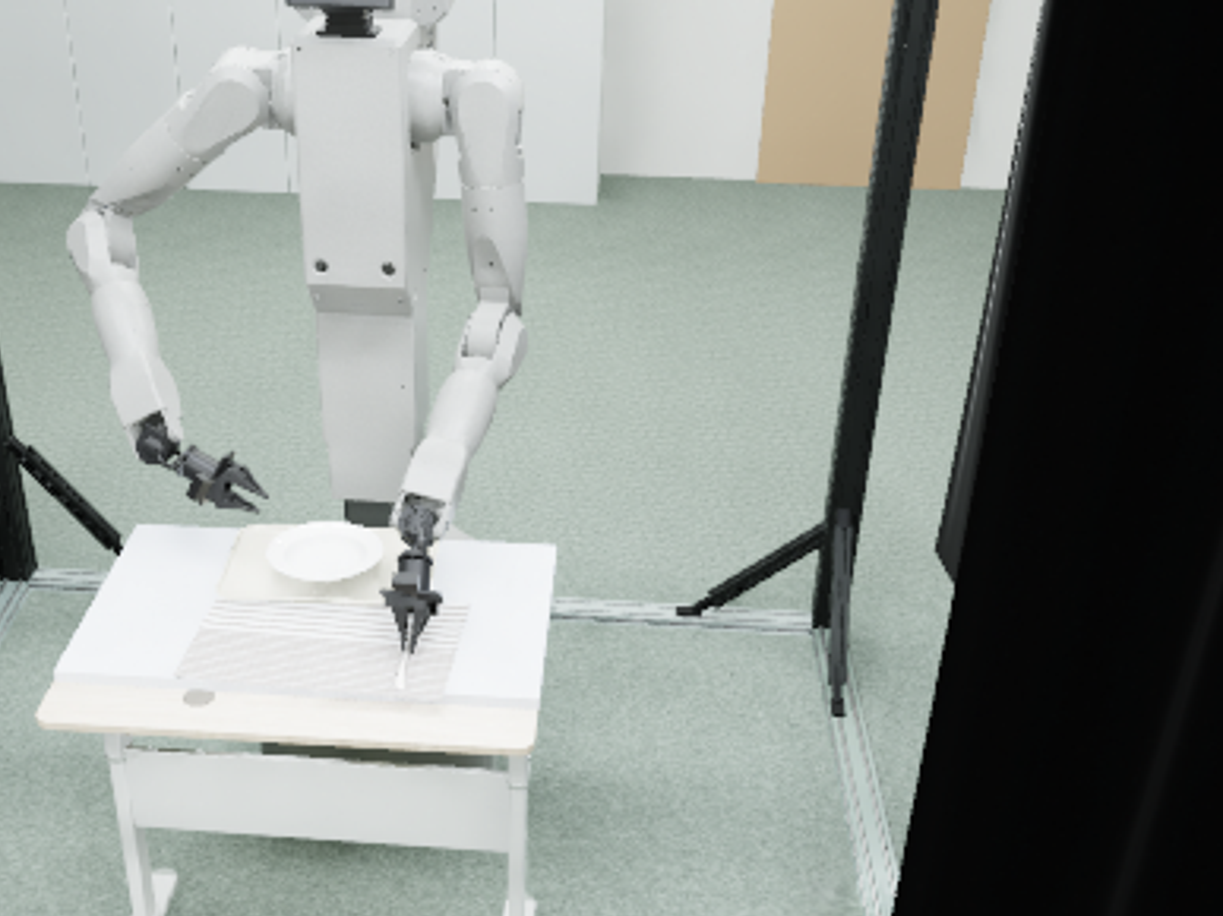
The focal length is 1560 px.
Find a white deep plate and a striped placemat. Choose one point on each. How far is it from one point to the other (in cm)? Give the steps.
White deep plate: pixel (333, 551), depth ≈ 287.1 cm
Striped placemat: pixel (358, 639), depth ≈ 264.5 cm
Difference across the image ≈ 17.2 cm
Depth difference = 287.1 − 264.5 = 22.6 cm
Total distance = √(difference across the image² + depth difference²) = √(17.2² + 22.6²) = 28.4 cm
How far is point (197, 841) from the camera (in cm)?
324.7
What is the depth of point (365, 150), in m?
2.623
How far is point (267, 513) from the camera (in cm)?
443.0
